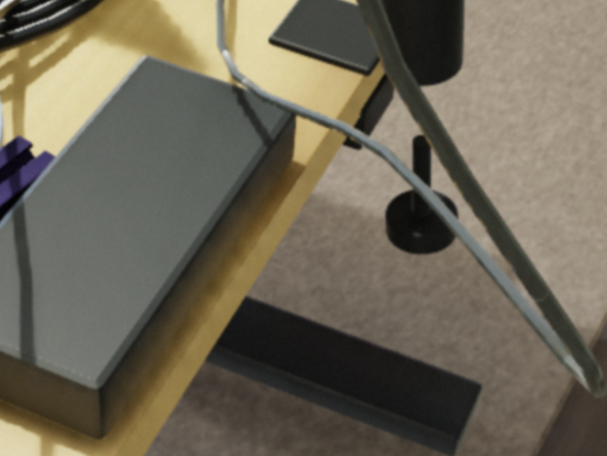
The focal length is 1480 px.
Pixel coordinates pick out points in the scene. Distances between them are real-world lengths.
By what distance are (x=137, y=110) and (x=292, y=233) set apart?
102.3 cm

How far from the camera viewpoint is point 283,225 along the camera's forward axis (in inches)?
26.75

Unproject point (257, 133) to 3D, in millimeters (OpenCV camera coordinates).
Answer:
(-20, -41, 646)

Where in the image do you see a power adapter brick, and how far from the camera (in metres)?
(116, 281), 0.581 metres

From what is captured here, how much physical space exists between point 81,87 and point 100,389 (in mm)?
210

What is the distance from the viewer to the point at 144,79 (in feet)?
2.18

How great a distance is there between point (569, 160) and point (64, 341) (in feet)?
4.26

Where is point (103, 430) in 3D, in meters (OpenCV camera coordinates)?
(-0.075, 0.076, 0.564)

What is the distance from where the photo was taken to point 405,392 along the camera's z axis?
1.45m

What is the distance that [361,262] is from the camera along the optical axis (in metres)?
1.65

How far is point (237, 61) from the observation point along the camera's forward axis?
732 millimetres

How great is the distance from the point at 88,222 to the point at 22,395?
0.08 meters

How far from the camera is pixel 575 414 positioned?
152.1cm

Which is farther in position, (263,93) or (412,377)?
(412,377)

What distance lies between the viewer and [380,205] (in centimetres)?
170.9

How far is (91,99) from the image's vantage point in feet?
2.31
